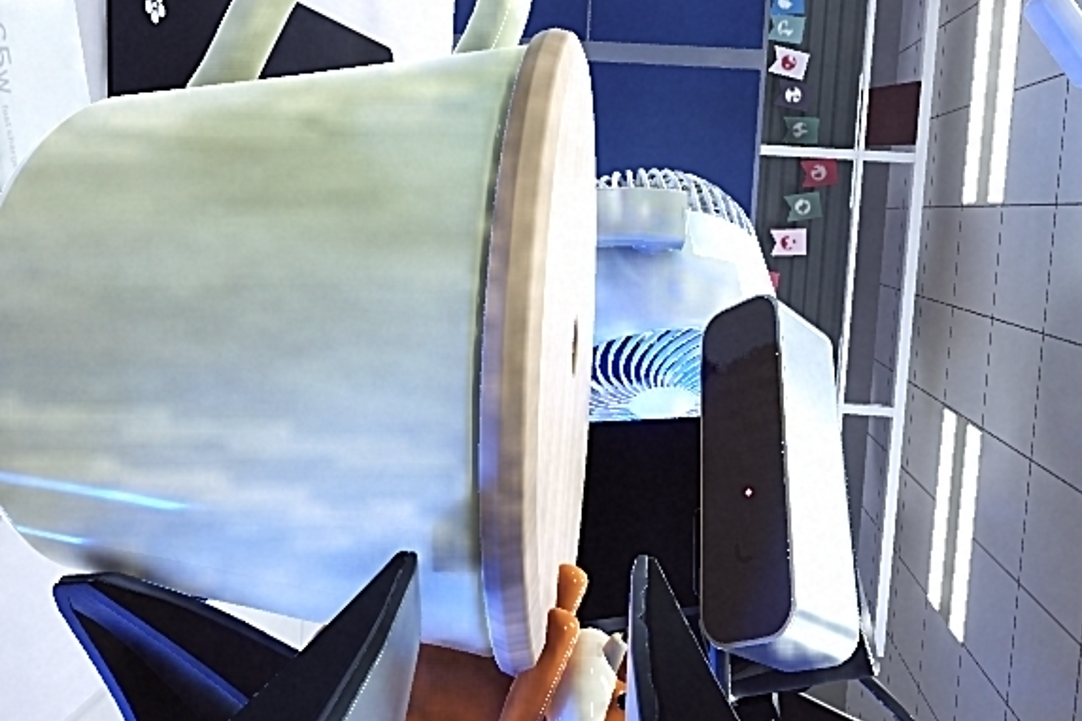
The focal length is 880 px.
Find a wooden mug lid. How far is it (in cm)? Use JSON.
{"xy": [546, 344], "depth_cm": 10.6}
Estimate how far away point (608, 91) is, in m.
1.73
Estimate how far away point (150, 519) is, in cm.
11.4
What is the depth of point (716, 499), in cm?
17.5
